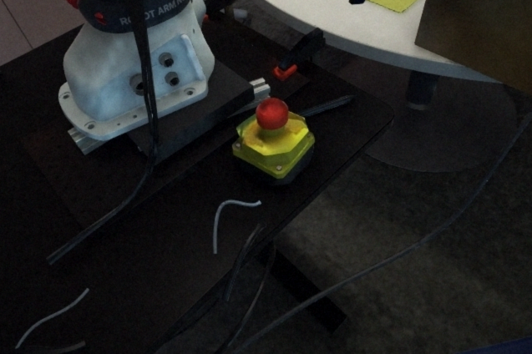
[request] For my lab report, what is the width of the stop button seen at <279, 145> in cm? Number only.
[reply] 10.2
